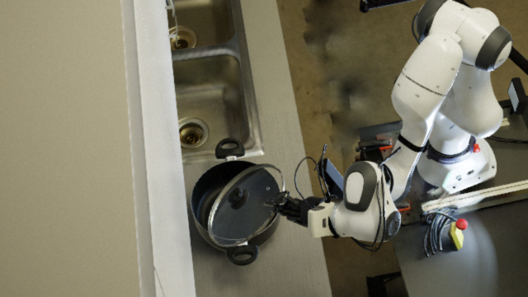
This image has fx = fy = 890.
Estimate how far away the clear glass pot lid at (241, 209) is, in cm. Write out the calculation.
Actual size ≈ 24.6 cm
Edge pixels: (212, 239), (280, 171)
Size in the image = √((280 − 212)² + (239 − 171)²) = 96 px
Depth = focal length × actual size / size in the image = 890 × 24.6 / 96 = 228.1 cm
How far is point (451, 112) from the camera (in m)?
2.22
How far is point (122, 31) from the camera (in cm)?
123.5
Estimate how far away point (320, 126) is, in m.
3.76
